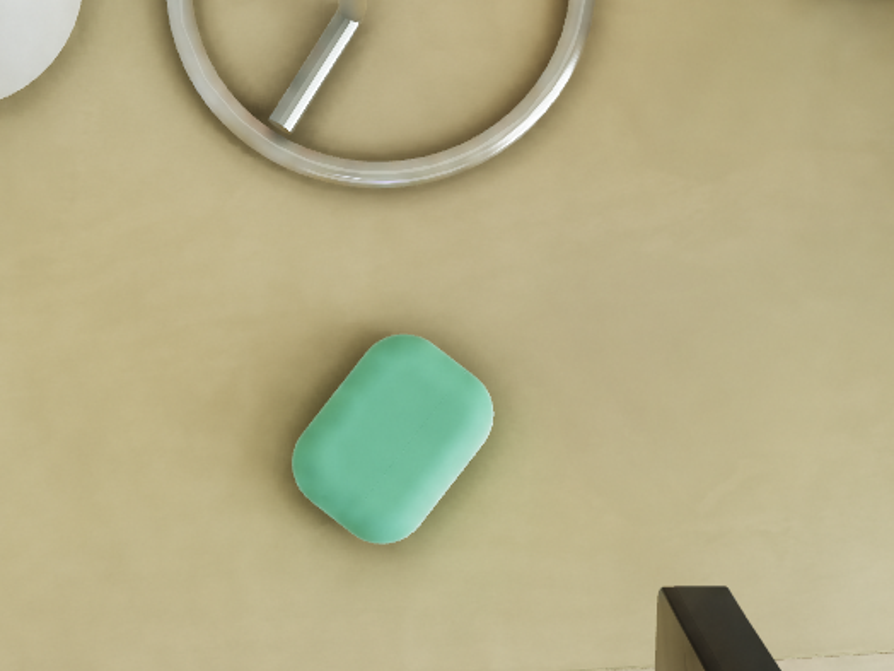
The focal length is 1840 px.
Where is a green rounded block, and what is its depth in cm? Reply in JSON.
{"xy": [386, 424], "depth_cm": 54.7}
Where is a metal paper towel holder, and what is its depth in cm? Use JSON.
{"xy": [217, 103], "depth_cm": 57.4}
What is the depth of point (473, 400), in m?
0.547
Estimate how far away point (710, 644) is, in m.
0.171
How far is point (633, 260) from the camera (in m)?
0.571
